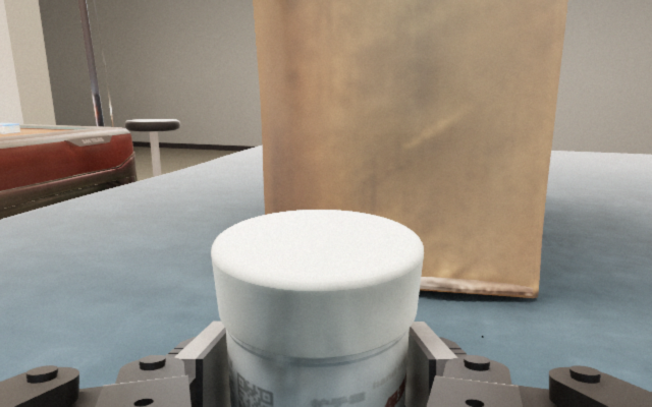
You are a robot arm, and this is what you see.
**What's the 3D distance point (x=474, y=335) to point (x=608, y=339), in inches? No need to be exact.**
2in

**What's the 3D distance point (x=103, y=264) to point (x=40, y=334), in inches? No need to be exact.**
3in

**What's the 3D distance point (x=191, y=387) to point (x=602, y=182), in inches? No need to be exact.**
21in

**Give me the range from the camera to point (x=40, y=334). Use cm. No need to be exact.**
18cm

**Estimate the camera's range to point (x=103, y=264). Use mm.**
252mm

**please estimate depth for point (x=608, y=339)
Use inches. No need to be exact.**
7in

